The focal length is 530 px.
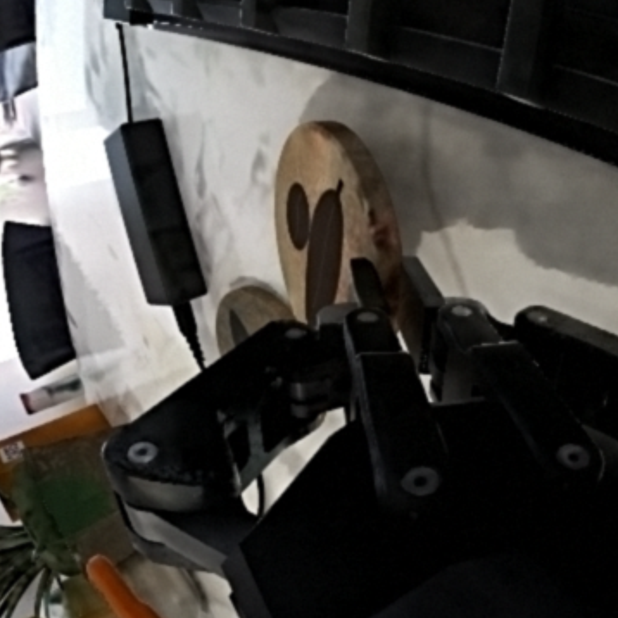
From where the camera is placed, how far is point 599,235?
147mm

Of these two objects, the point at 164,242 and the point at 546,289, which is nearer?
the point at 546,289

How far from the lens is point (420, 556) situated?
0.226 feet

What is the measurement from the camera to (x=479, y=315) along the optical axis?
0.126 meters

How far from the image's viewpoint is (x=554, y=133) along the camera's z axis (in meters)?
0.141

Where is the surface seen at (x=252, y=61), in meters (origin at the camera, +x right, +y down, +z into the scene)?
(-0.029, -0.123, 0.243)

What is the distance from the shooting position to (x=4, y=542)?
0.543 m

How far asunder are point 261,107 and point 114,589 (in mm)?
271

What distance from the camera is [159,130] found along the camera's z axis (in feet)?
1.085

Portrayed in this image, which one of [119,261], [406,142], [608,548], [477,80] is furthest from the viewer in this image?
[119,261]

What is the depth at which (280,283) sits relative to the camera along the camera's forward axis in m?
0.289

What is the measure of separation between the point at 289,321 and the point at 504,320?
98 mm

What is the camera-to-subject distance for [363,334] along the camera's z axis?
119mm

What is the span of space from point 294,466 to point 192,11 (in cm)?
28.5

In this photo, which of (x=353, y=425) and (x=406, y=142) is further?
(x=406, y=142)

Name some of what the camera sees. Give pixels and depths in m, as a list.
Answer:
- black power adapter [147,190]: 0.327 m
- green plant [75,515]: 0.532 m

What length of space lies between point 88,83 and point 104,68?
4.8cm

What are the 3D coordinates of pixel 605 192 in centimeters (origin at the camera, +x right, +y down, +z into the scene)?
(9.0, -3.3, 14.1)
